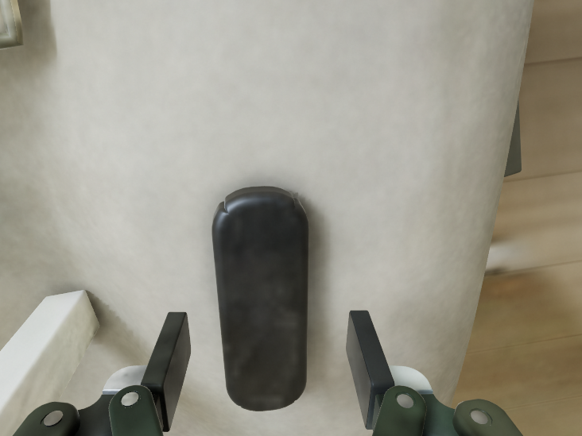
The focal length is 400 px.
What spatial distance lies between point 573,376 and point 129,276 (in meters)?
1.078

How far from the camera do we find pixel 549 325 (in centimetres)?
86.0

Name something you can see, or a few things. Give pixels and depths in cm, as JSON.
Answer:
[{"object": "dark oblong remote", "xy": [261, 218], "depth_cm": 15.2}]

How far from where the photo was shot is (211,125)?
0.150 meters

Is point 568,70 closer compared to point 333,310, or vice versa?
point 333,310

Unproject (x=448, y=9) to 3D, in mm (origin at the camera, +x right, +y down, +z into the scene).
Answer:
(59, -79, 151)

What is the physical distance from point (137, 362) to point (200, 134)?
0.186 metres

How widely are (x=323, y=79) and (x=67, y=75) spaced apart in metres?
0.105

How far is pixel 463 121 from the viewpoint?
17.6cm

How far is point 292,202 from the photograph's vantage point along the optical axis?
153mm

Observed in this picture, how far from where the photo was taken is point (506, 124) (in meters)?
0.195

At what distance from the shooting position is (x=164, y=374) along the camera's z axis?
0.125m

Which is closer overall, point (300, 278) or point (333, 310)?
point (300, 278)

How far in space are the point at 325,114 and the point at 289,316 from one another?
3.39 inches

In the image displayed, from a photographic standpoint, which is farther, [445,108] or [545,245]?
[545,245]

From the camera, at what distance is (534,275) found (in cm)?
79.8

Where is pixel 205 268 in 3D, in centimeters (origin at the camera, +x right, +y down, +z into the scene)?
(-4.0, 2.3, 18.3)

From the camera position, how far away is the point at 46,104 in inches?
6.82
